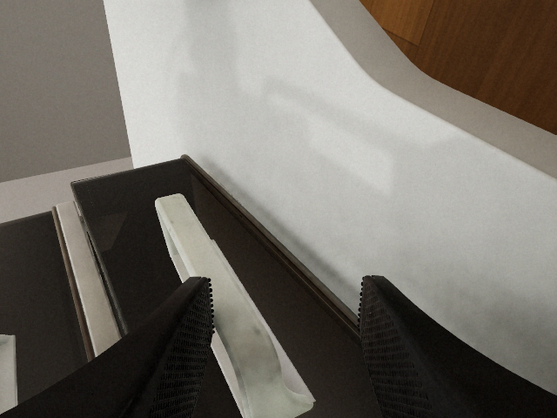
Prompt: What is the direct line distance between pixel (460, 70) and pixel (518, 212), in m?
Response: 0.923

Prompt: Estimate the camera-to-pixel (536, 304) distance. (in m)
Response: 0.101

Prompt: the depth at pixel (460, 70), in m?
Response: 0.890

